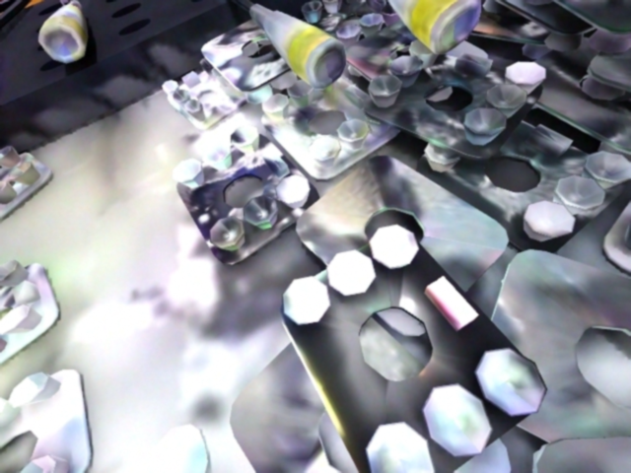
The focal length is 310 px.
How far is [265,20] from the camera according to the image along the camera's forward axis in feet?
0.36

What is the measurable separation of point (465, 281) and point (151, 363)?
0.08 m

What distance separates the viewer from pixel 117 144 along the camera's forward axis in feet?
0.44

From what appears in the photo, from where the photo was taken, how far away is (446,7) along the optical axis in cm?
8.5

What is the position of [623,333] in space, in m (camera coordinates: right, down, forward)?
(0.068, 0.021, 0.068)

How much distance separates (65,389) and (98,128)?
11.5 centimetres

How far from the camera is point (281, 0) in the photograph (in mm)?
148

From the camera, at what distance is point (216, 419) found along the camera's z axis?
0.07 meters

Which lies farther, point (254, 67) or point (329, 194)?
point (254, 67)

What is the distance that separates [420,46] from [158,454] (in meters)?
0.14

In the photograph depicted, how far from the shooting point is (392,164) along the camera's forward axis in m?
0.09

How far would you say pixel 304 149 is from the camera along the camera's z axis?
0.11 m

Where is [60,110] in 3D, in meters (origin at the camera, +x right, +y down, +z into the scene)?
(-0.113, -0.056, 0.137)

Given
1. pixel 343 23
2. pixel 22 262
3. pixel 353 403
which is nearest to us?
pixel 353 403

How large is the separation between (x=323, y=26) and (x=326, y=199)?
0.354 feet

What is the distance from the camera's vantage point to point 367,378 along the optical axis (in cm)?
6.3

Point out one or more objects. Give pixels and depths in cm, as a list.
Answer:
- dark rectangular plate (455, 398): 5.5 cm

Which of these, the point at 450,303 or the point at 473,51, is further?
the point at 473,51
